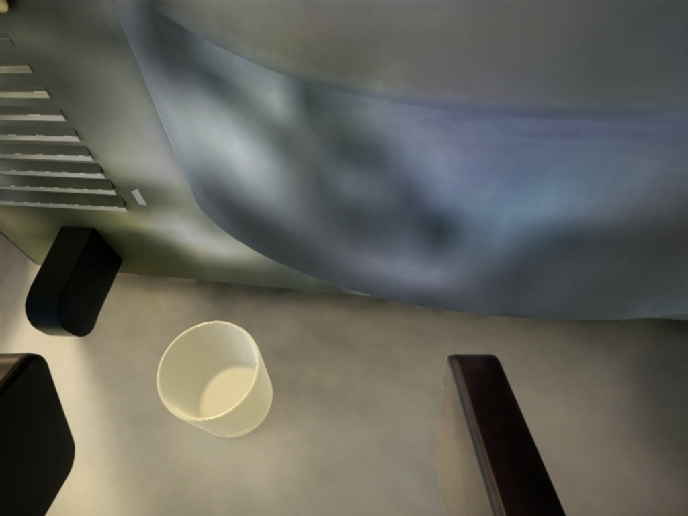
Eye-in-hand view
I need to know which is nearer the camera, point (37, 81) or the small translucent cup at pixel (214, 370).
(A) point (37, 81) (B) the small translucent cup at pixel (214, 370)
Answer:
(A)
In three-dimensional space, how far apart are point (177, 439) and the small translucent cup at pixel (214, 370)?
(A) 32 mm (B) 18 mm
Answer:
(A)
Depth of point (80, 372) from the viewer?
(A) 434 mm (B) 237 mm
Answer:
(B)
Now find how far point (37, 81) is from point (145, 179).
(A) 43 mm (B) 90 mm (C) 191 mm
Answer:
(A)
Which is the closer of the two, point (145, 179) or point (121, 412)?
(A) point (145, 179) (B) point (121, 412)
Answer:
(A)
